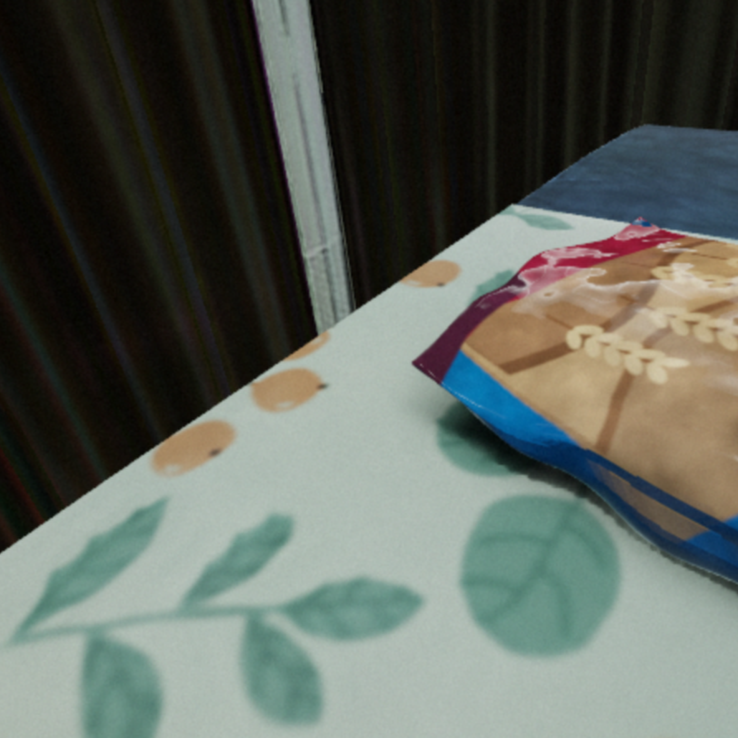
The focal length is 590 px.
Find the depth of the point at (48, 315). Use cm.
49.6
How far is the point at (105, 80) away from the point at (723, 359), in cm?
46.1
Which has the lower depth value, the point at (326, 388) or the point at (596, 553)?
point at (596, 553)
